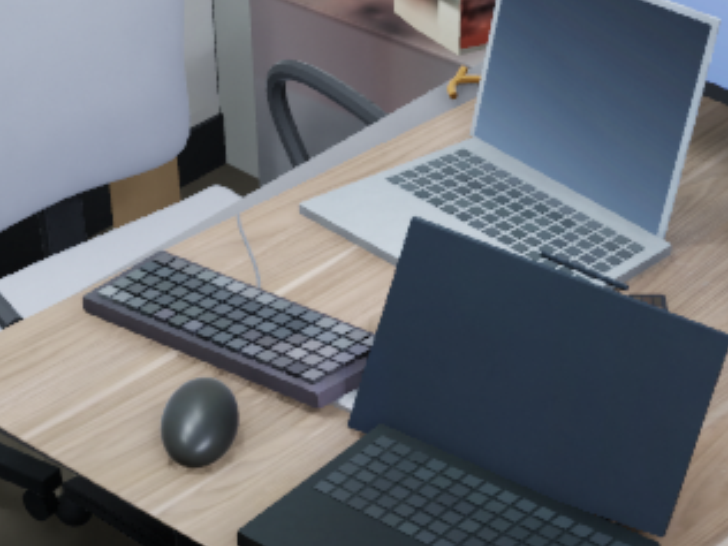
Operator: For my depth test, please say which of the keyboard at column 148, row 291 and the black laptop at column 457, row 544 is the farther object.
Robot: keyboard
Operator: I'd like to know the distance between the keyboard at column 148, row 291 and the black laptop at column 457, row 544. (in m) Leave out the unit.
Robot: 0.51
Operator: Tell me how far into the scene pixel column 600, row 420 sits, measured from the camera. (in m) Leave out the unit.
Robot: 2.15
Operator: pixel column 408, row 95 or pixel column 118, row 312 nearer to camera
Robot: pixel column 118, row 312
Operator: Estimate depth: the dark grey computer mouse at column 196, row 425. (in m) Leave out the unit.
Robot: 2.26
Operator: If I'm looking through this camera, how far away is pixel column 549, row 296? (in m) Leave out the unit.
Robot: 2.18
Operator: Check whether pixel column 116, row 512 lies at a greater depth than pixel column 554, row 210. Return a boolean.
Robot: True
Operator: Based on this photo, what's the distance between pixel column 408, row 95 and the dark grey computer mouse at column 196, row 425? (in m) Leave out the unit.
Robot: 1.04
